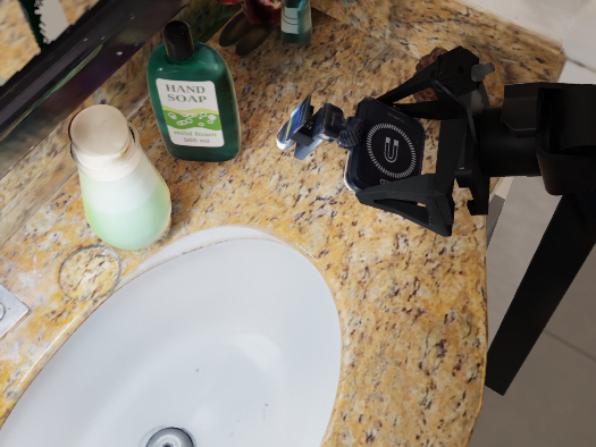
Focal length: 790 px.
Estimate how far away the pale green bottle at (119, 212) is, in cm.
68.2
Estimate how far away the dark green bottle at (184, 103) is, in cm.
75.2
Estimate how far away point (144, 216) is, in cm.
69.4
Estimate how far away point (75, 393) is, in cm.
74.5
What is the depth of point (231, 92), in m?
0.725
